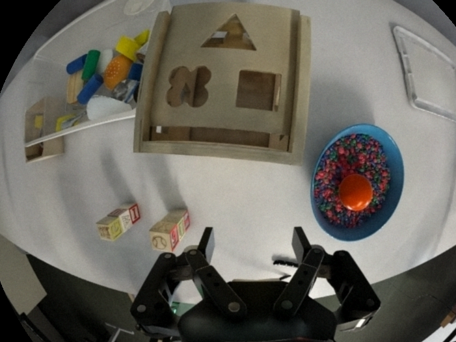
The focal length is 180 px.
**Is the gripper currently to the right of the blue bowl at pixel [371, 229], so that it must move left?**
no

**Sideways distance, fingertips to the green cylinder at pixel [92, 65]? Measure in centimetres.**
The horizontal offset in the image from the tool tip to the green cylinder at pixel [92, 65] is 29.9 cm left.

**Starting from the current fingertip position, how should the arm move in the gripper frame to reach the orange ball at pixel [356, 192]? Measure in centimetres.**
The displacement from the fingertips to the orange ball at pixel [356, 192] in the end-effector frame is 13.7 cm right, 2.5 cm up and 4.0 cm forward.

**How far would the fingers have to move in a straight line to touch the spot at pixel [194, 210]? Measure in centimetres.**
The distance from the fingertips to the spot at pixel [194, 210] is 15.1 cm.

**which direction should the robot hand go, and how much, to face the spot at pixel [354, 39] straight on
Measure in centimetres.**
The gripper is lined up with the spot at pixel [354, 39] once it moves 19.8 cm right and 29.2 cm up.

**am i left of the spot at pixel [258, 212]**
yes

